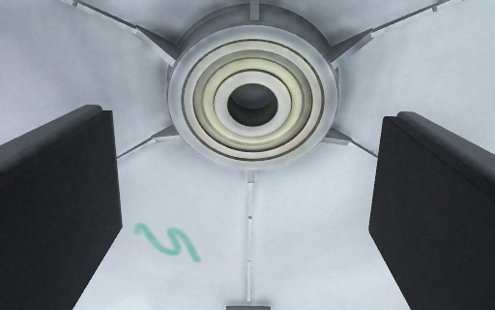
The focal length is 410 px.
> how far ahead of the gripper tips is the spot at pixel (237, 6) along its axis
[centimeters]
1.0 cm
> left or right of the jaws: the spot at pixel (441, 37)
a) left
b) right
b
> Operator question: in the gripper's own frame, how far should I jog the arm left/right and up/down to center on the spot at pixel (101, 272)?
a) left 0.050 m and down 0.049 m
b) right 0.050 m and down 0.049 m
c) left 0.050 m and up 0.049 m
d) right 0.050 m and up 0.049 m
a
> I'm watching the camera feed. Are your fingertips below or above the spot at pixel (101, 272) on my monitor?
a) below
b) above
b
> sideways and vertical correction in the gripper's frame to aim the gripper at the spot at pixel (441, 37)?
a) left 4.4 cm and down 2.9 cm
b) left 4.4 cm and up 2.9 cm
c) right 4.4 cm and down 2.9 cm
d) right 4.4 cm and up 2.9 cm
d
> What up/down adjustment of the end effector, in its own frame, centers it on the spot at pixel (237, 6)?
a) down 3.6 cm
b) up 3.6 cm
b
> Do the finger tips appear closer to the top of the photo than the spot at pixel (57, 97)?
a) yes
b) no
b
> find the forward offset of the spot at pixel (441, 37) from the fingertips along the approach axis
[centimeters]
1.0 cm
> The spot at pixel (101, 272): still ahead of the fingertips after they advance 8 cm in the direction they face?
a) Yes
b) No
b
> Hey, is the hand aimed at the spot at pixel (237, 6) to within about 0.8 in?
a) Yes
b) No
b
